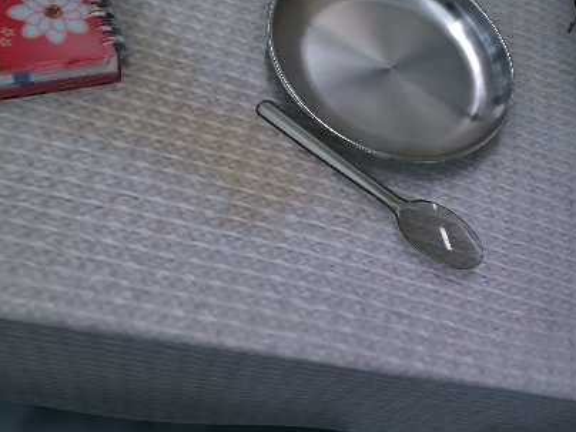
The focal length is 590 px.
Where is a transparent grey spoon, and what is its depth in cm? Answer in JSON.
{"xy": [454, 247], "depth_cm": 29.0}
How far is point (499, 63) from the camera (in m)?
0.340
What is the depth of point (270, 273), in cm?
26.2
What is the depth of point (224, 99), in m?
0.290
